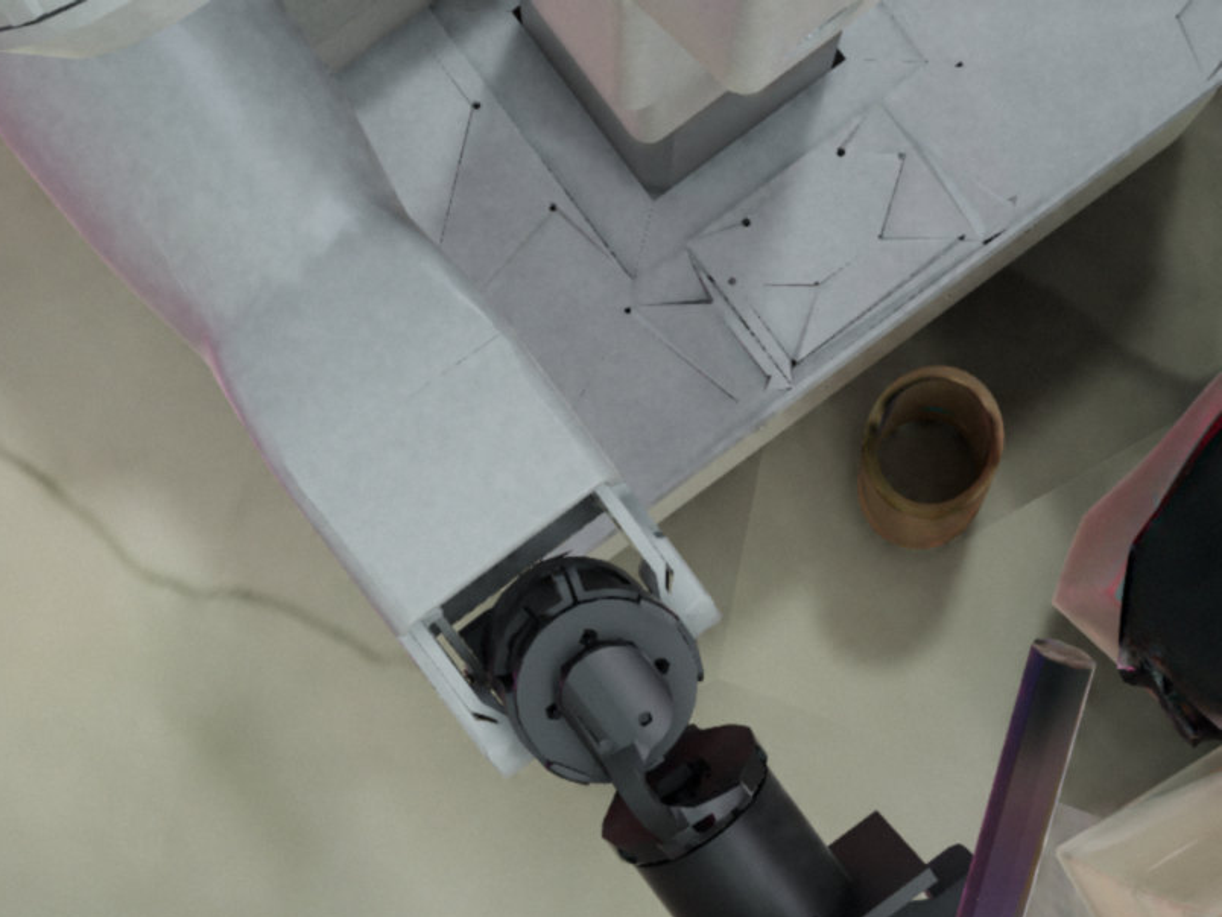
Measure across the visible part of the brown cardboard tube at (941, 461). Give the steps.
Actual size: about 7.2 cm
Edge pixels: (864, 435), (994, 479)
Size in the image = sqrt((994 - 864)^2 + (479 - 435)^2) = 137 px
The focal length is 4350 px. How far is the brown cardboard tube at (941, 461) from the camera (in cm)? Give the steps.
Depth = focal length * actual size / size in the image = 4350 * 7.2 / 137 = 228.6 cm
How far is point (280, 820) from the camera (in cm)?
245.4
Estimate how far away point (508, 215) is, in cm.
222.1
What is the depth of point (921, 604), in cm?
244.6
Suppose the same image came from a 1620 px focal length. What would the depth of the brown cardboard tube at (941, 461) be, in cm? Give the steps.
Depth = focal length * actual size / size in the image = 1620 * 7.2 / 137 = 85.1 cm
